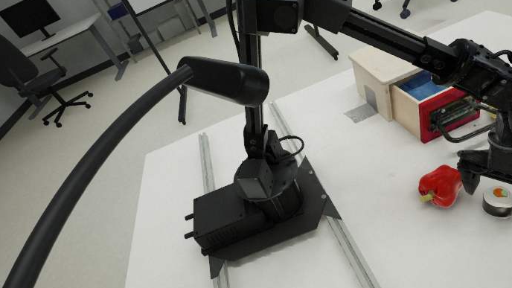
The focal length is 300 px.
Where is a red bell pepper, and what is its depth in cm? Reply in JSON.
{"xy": [442, 180], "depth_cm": 43.8}
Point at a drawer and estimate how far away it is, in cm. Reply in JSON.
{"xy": [440, 120], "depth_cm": 52.2}
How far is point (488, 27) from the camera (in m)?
0.756
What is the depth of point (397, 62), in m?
0.597
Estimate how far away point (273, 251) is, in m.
0.505
